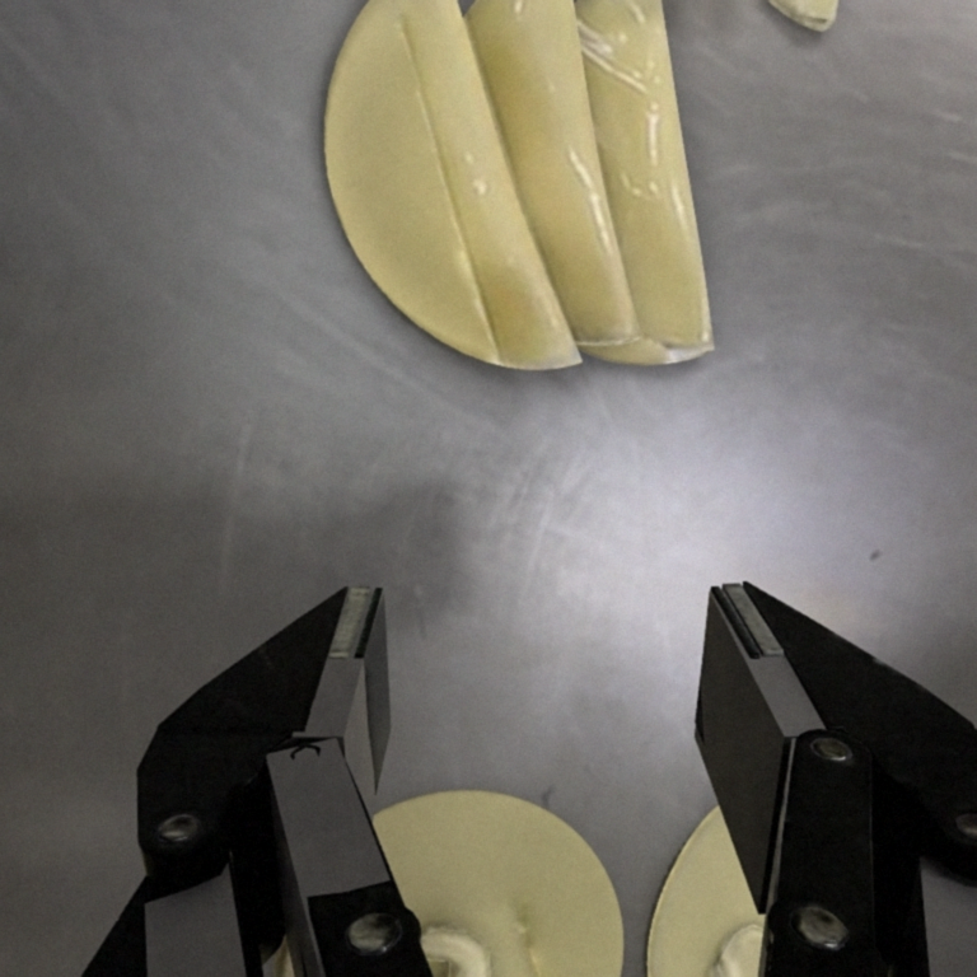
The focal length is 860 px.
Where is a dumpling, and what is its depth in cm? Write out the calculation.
Position in the image: (382, 130)
Opposite edges: (363, 8), (485, 362)
Span in pixels = √((485 - 363)² + (362 - 8)²) = 374 px
Actual span ≈ 8.3 cm
Distance = focal length × actual span / span in pixels = 860 × 8.3 / 374 = 19.1 cm
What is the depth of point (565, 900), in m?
0.219
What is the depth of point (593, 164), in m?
0.196
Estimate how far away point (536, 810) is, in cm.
21.7
